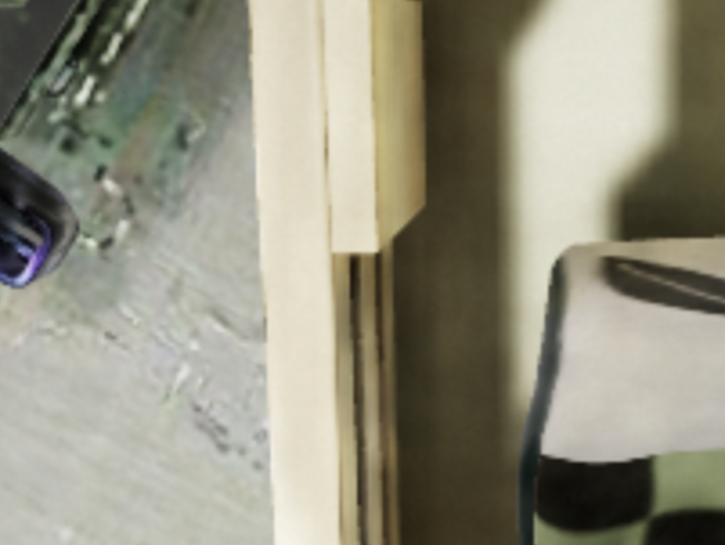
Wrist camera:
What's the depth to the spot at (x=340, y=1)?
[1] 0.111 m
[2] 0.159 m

2

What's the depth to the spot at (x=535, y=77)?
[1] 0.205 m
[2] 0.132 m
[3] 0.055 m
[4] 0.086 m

1

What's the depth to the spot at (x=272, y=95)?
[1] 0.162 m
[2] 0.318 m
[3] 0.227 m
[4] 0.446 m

1

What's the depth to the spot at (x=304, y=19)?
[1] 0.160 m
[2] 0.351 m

1

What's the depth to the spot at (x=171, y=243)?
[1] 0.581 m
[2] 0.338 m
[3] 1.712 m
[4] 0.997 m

4

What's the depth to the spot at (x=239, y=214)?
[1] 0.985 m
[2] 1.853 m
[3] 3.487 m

1

